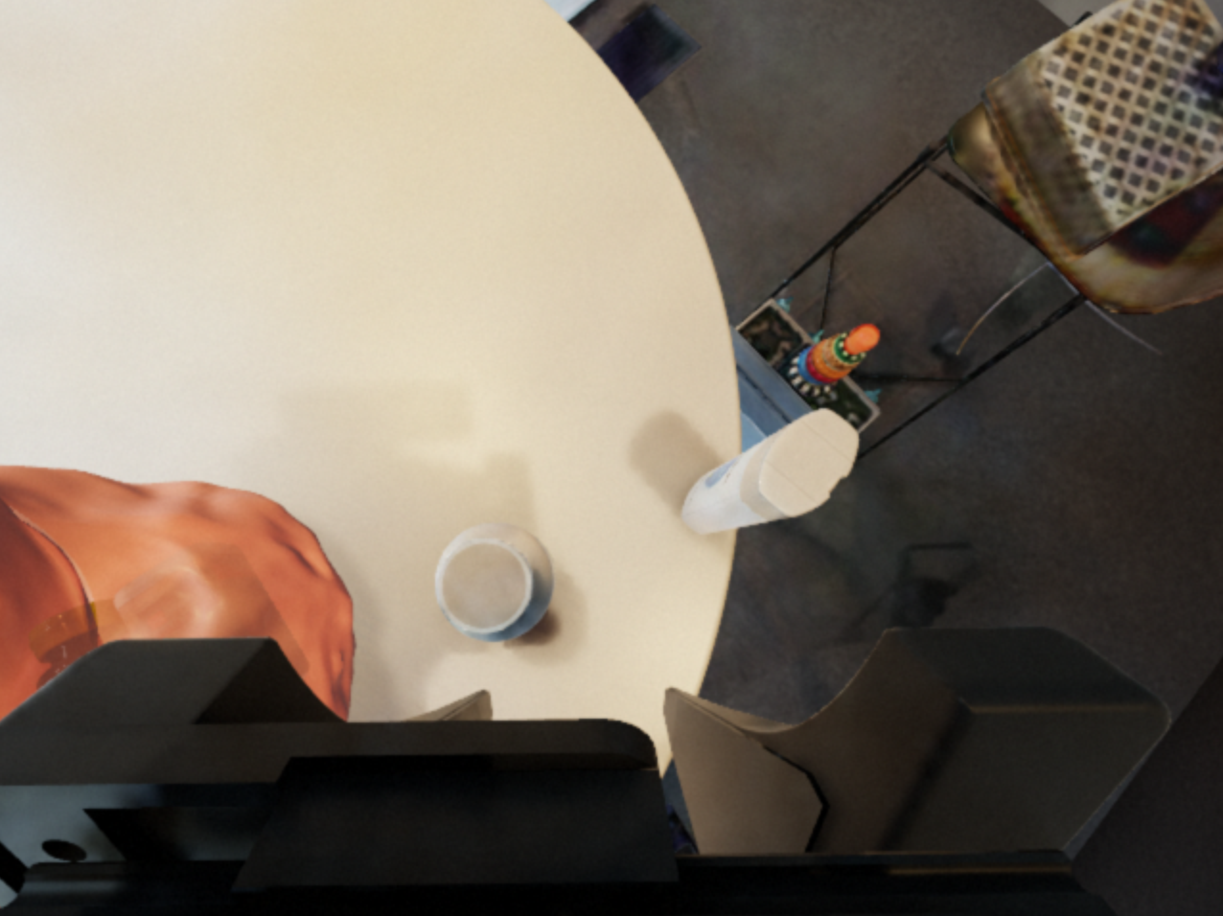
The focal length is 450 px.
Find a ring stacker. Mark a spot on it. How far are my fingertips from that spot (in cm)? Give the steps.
Where the fingertips would meet: pixel (577, 700), depth ≈ 15.2 cm
Ring stacker: pixel (815, 363), depth ≈ 94.3 cm
Ahead = object depth - fingertip depth = 94.3 - 15.2 = 79.1 cm
Right of the fingertips ≈ 50.5 cm
Down from the fingertips ≈ -35.1 cm
Distance = sqrt(ahead^2 + right^2 + down^2) = sqrt(79.1^2 + 50.5^2 + (-35.1)^2) = 100.2 cm
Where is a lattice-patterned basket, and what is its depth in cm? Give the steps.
Pixel: (1164, 100)
Edges: (1070, 28), (1176, 195)
Apparent span = sqrt((1176 - 1070)^2 + (195 - 28)^2) = 198 px
True span ≈ 29.2 cm
Distance = focal length * true span / apparent span = 450 * 29.2 / 198 = 66.4 cm
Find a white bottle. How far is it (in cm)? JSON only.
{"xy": [712, 499], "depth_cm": 22.9}
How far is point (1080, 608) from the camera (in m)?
1.378
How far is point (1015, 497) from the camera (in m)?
1.414
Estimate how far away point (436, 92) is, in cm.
32.2
